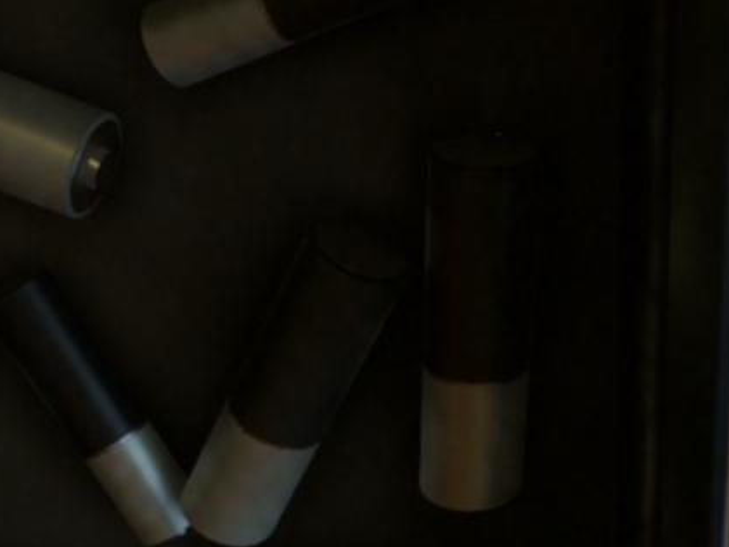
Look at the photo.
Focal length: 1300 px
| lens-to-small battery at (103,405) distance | 19.3 cm |
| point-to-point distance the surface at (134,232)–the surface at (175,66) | 3.1 cm |
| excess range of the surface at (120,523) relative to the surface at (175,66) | 4.3 cm |
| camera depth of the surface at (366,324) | 17.2 cm |
